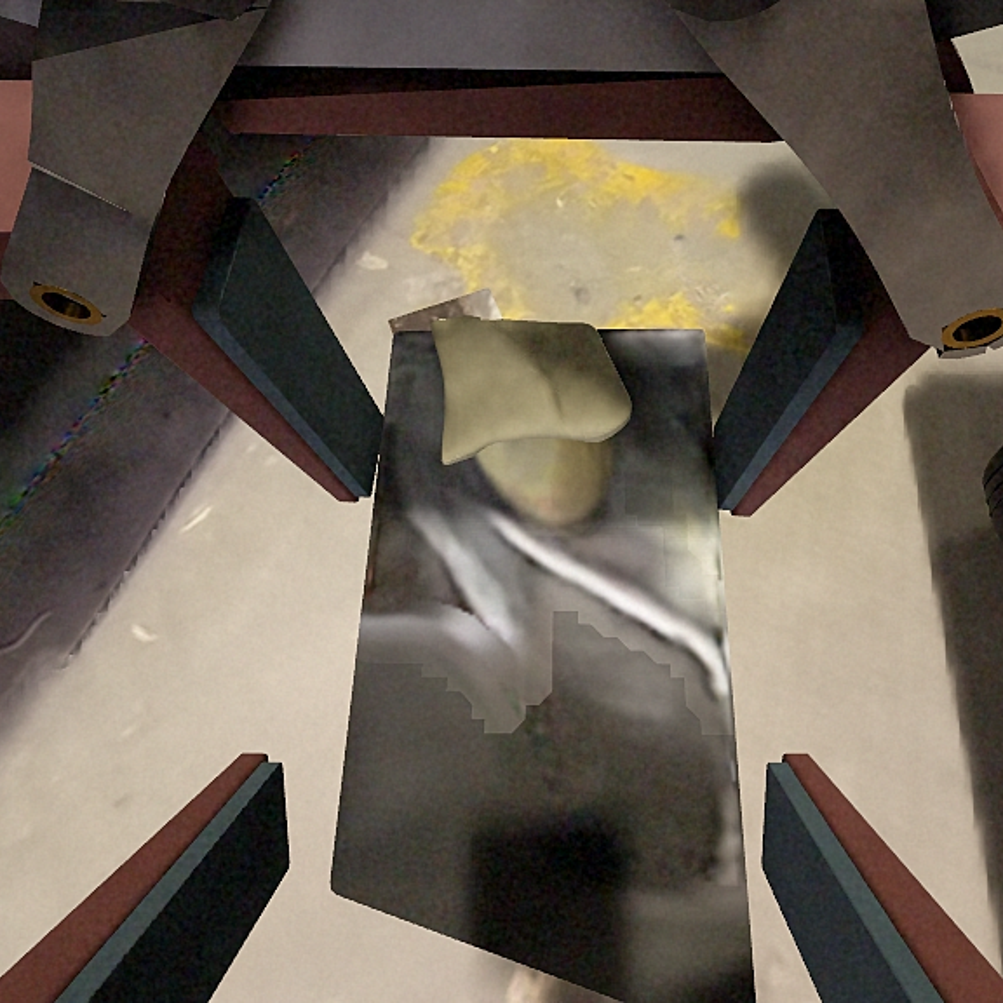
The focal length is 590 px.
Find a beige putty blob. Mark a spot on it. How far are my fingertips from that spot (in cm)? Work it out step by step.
Where the fingertips would meet: at (529, 764), depth ≈ 11.1 cm
Beige putty blob: at (484, 378), depth ≈ 12.5 cm
Ahead = object depth - fingertip depth = 12.5 - 11.1 = 1.4 cm
Right of the fingertips ≈ -1.0 cm
Down from the fingertips ≈ -7.6 cm
Total distance = √(ahead² + right² + down²) = √(1.4² + (-1.0)² + (-7.6)²) = 7.8 cm
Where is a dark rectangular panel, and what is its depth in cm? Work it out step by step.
Location: (578, 643)
Edge pixels: (355, 668), (731, 665)
Apparent span = √((731 - 355)² + (668 - 665)²) = 376 px
Physical span ≈ 7.2 cm
Distance from the camera = focal length × physical span / apparent span = 590 × 7.2 / 376 = 11.3 cm
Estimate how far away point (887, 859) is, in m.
0.07
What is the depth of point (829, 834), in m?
0.08
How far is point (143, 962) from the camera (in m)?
0.06
